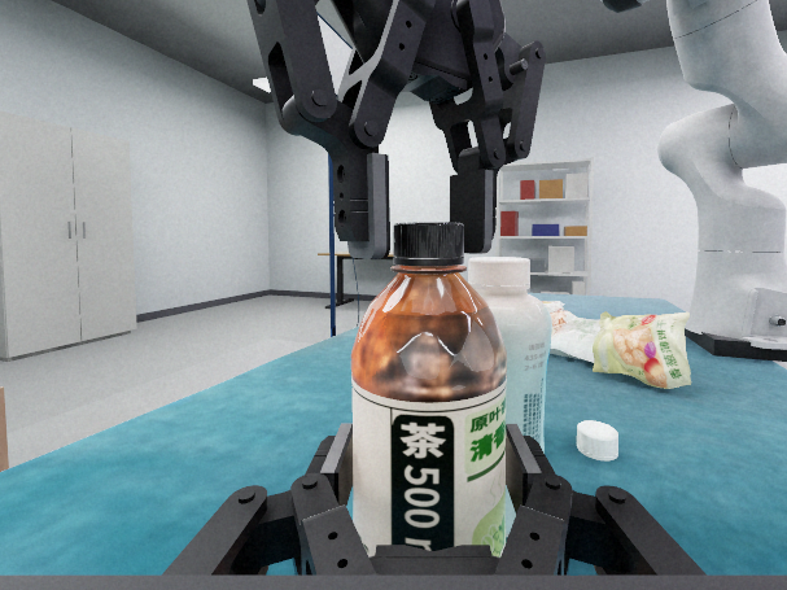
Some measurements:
What is the current distance between the fingertips and the yellow snack bag near (x=659, y=357) (millimeters)?
391 millimeters.
